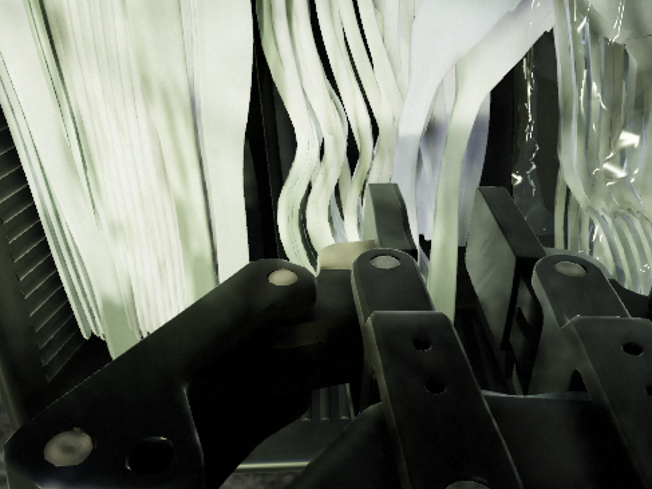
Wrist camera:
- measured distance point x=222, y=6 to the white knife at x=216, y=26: 0.6 centimeters
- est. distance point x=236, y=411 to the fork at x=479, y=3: 13.5 centimeters
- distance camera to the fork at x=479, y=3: 19.7 centimeters
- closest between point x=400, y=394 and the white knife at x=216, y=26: point x=400, y=394
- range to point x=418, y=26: 19.8 centimeters
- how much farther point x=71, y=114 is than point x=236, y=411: 9.6 centimeters
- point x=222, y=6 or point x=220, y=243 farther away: point x=220, y=243
